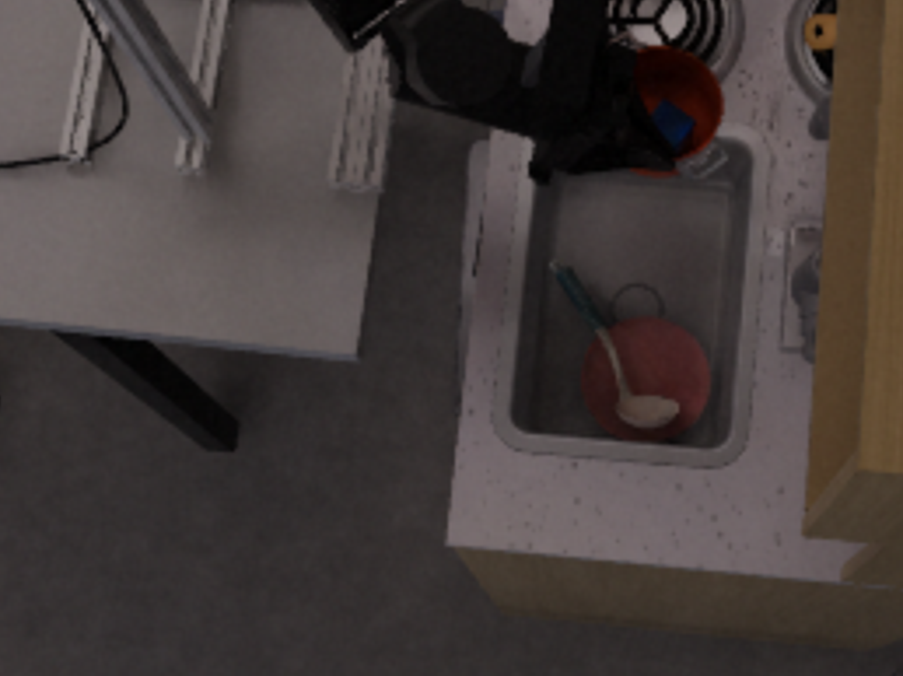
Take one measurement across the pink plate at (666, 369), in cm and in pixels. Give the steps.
Physical size ≈ 9.7 cm
Edges: (581, 380), (709, 380)
Apparent size = 709 - 581 = 128 px
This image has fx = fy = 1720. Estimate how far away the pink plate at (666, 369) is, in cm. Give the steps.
Distance = focal length × physical size / apparent size = 1720 × 9.7 / 128 = 130.3 cm
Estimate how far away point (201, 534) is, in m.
1.85
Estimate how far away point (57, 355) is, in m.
1.90
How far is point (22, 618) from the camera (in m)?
1.84
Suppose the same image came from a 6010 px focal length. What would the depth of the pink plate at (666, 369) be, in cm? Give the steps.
Distance = focal length × physical size / apparent size = 6010 × 9.7 / 128 = 455.4 cm
